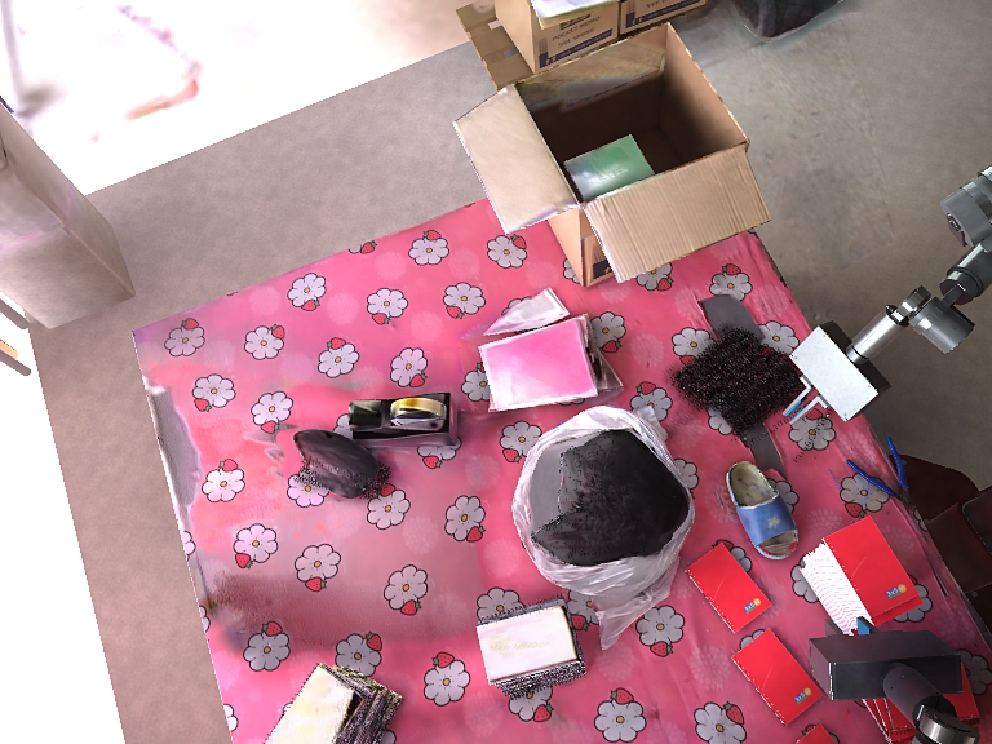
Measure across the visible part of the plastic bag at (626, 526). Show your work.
True size ≈ 32.8 cm
Edges: (547, 431), (671, 581)
Size in the image = √((671 − 547)² + (581 − 431)²) = 195 px
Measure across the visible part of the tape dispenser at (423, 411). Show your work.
True size ≈ 9.5 cm
Edges: (391, 411), (445, 411)
Size in the image = 445 − 391 = 54 px
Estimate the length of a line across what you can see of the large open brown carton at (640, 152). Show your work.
True size ≈ 44.5 cm
Edges: (496, 212), (732, 114)
Size in the image = √((732 − 496)² + (212 − 114)²) = 256 px
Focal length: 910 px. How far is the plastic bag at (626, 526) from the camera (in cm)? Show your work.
Distance from the camera = focal length × true size / size in the image = 910 × 32.8 / 195 = 153.1 cm
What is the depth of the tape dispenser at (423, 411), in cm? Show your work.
Distance from the camera = focal length × true size / size in the image = 910 × 9.5 / 54 = 160.1 cm
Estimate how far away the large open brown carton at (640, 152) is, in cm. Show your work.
Distance from the camera = focal length × true size / size in the image = 910 × 44.5 / 256 = 158.2 cm
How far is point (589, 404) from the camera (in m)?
1.687
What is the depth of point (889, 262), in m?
2.651
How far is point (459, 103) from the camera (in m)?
3.011
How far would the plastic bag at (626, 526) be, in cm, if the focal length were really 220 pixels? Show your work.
Distance from the camera = focal length × true size / size in the image = 220 × 32.8 / 195 = 37.0 cm
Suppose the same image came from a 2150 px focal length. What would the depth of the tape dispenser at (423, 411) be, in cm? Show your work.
Distance from the camera = focal length × true size / size in the image = 2150 × 9.5 / 54 = 378.2 cm
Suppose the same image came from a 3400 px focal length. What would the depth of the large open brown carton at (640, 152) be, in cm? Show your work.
Distance from the camera = focal length × true size / size in the image = 3400 × 44.5 / 256 = 591.0 cm
